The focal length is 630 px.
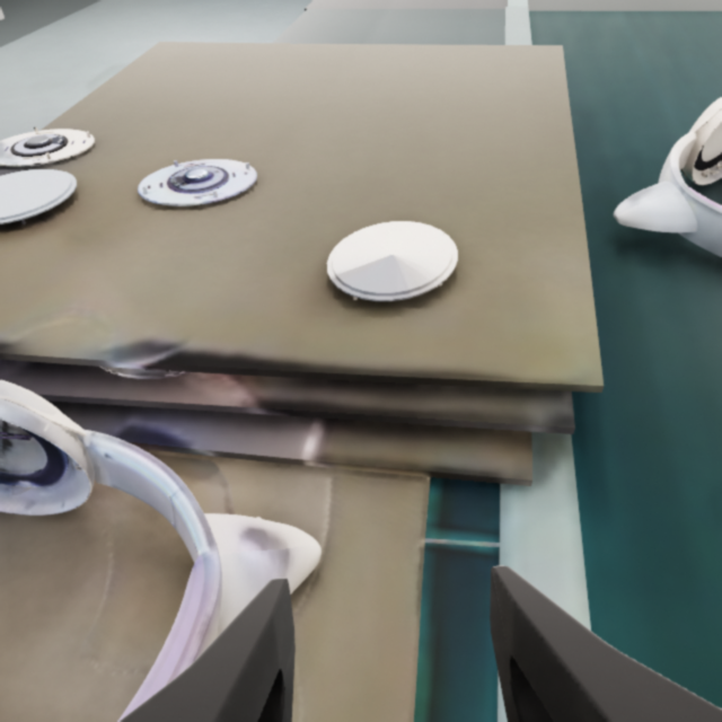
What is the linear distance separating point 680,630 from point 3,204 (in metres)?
0.479

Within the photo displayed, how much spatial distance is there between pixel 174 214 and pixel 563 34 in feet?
2.469

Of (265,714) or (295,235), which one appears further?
(295,235)

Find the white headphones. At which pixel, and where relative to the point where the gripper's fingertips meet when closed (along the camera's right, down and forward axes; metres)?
(684, 203), offset (0.225, -0.155, 0.337)

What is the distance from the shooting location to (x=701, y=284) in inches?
17.22

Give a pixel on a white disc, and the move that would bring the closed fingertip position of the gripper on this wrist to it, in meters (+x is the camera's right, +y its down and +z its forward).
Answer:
(58,144), offset (-0.262, -0.226, 0.422)

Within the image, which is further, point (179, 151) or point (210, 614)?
point (179, 151)

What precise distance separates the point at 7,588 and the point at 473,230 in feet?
1.060

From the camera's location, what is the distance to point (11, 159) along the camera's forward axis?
518 millimetres

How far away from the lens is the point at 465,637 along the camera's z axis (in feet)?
0.832

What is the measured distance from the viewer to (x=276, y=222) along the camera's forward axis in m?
0.431

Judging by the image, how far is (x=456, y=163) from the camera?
1.615 ft

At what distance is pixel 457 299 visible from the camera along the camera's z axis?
0.354 metres

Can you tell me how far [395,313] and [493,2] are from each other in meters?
0.970

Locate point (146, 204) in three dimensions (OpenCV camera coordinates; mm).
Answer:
(-157, -114, 459)

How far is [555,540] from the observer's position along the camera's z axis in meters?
0.282

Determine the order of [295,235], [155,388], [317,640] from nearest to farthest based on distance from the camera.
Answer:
[317,640] < [155,388] < [295,235]

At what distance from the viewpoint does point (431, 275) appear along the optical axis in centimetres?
35.6

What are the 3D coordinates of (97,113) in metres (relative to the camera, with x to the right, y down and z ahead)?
(-0.254, -0.239, 0.607)
